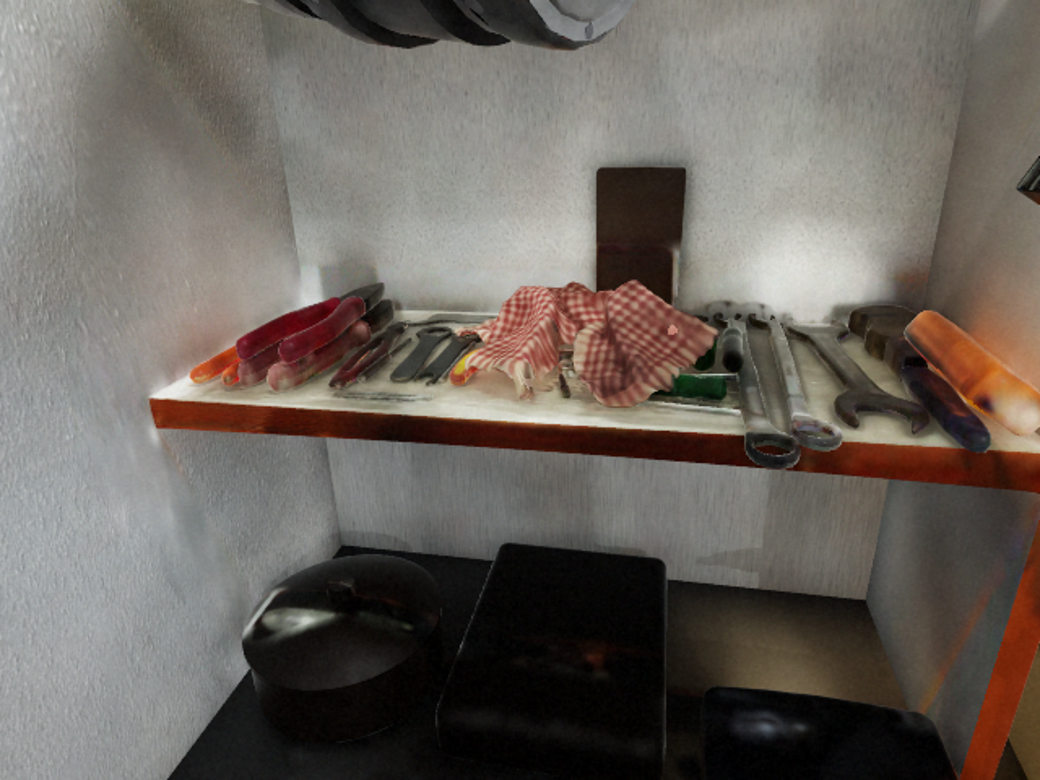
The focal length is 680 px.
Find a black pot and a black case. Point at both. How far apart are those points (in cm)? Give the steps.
Black pot: at (333, 686), depth ~ 61.3 cm
Black case: at (530, 645), depth ~ 67.4 cm
Offset across the image ~ 17.9 cm
Depth offset = 67.4 - 61.3 = 6.1 cm
Straight-line distance = sqrt(offset across the image**2 + depth offset**2) = sqrt(17.9**2 + 6.1**2) = 18.9 cm
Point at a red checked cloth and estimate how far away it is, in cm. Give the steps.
Location: (619, 368)
Edge pixels: (482, 347), (714, 341)
Apparent size = sqrt((714 - 482)**2 + (347 - 341)**2) = 232 px
True size ~ 19.2 cm
Depth = focal length * true size / apparent size = 680 * 19.2 / 232 = 56.3 cm
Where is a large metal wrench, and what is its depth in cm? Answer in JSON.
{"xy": [826, 342], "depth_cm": 62.4}
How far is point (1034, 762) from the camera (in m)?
0.583
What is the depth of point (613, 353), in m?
0.549
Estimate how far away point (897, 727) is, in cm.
57.5
